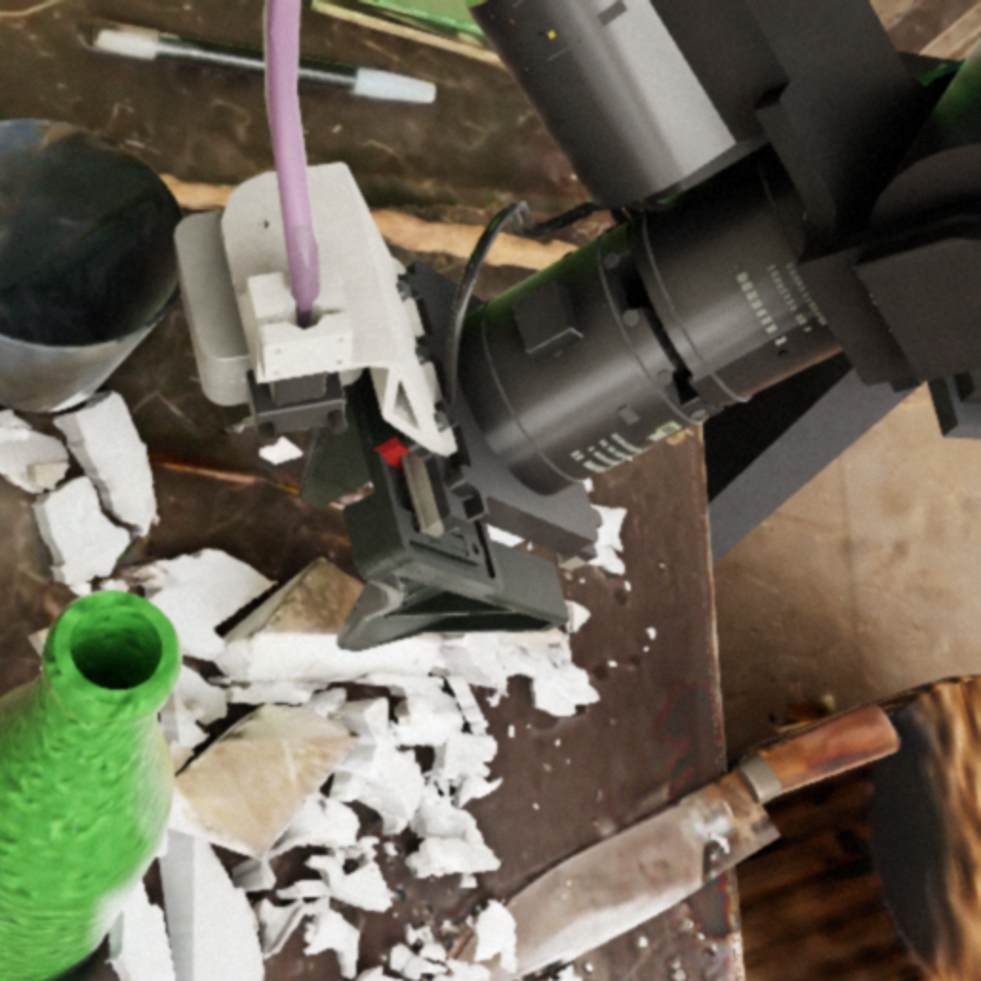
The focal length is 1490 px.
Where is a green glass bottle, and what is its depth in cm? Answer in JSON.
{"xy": [80, 821], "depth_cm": 33.5}
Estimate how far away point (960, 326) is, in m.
0.311
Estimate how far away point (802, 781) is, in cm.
58.6
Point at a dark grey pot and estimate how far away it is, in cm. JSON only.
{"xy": [33, 296], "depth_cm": 57.5}
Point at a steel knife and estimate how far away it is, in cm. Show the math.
Pixel: (665, 865)
Edge pixels: (651, 815), (694, 891)
Span in pixels = √((694 - 651)² + (891 - 815)²) = 87 px
True span ≈ 3.2 cm
Depth = focal length · true span / span in pixels = 1490 · 3.2 / 87 = 54.8 cm
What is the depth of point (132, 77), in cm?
63.7
